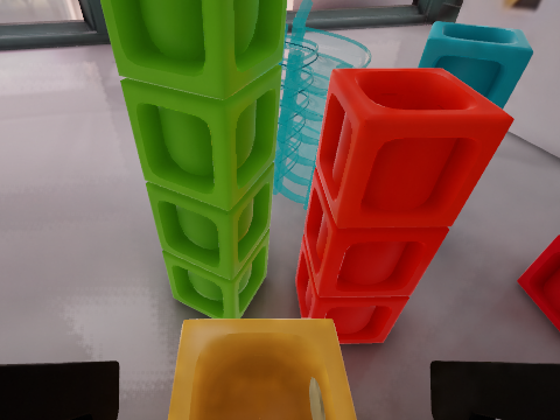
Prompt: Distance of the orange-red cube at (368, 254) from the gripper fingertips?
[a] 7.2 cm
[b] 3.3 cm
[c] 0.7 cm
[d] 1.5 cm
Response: [a]

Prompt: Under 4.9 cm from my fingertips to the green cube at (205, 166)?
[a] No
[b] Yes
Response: [a]

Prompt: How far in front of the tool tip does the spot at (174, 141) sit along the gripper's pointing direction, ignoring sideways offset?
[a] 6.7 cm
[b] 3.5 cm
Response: [b]

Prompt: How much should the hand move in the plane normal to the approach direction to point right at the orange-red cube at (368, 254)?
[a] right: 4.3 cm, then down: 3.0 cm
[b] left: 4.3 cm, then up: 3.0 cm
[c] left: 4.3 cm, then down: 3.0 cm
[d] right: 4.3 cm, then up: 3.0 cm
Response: [d]

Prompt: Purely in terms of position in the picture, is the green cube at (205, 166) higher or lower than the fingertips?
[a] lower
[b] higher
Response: [b]

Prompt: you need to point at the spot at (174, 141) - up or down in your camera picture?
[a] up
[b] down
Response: [a]

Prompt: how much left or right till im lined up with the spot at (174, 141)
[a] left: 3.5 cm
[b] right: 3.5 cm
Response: [a]

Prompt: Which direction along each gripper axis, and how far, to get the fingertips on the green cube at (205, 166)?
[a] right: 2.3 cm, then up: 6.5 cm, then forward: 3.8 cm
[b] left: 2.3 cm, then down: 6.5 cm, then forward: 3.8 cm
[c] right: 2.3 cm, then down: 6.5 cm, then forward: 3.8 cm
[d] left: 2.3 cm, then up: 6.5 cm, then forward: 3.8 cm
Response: [d]

